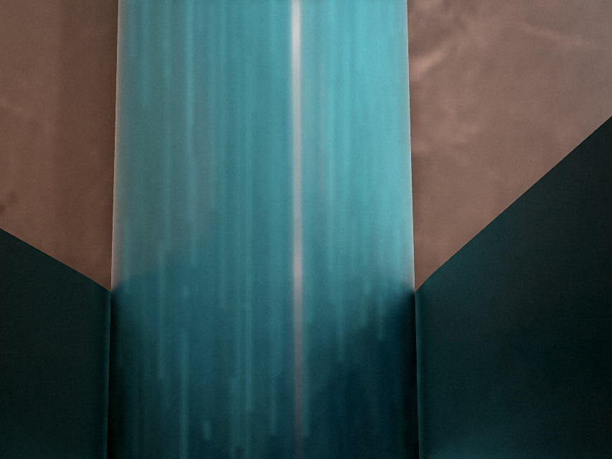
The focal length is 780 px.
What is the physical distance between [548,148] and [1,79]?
0.271 ft

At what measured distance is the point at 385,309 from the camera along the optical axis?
0.257ft

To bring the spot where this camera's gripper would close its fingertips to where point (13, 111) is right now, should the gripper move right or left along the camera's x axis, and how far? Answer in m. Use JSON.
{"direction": "left", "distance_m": 0.039}

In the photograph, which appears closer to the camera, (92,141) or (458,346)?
(458,346)

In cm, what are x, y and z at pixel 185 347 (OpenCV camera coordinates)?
(-1.1, 1.1, 7.4)

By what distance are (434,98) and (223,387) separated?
60mm

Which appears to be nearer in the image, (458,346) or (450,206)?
(458,346)

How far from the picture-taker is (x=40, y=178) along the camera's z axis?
12.0 cm

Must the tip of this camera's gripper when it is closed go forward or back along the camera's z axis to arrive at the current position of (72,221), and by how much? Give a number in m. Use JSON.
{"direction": "forward", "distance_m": 0.021}

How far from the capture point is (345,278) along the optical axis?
75 mm

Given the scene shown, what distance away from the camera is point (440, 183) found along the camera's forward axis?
0.375 ft

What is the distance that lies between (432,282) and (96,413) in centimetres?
3.7

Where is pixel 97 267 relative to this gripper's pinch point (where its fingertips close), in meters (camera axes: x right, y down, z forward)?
(-0.026, -0.008, 0.021)

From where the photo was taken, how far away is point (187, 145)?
0.246 ft

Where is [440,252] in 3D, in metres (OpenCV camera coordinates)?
(0.020, 0.003, 0.115)

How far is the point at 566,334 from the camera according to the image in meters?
0.04

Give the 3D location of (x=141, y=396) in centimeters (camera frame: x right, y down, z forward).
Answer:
(-1.6, 1.6, 7.7)

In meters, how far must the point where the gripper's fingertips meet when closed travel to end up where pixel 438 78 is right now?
0.05

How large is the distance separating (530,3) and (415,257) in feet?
0.13

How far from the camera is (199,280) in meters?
0.07

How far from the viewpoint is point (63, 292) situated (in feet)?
0.23

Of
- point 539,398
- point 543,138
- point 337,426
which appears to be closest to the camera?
point 539,398

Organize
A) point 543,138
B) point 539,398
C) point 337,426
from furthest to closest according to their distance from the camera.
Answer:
point 543,138, point 337,426, point 539,398

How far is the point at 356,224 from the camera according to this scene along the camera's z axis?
76 mm

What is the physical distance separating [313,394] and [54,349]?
2.4cm

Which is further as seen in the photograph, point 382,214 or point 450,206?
point 450,206
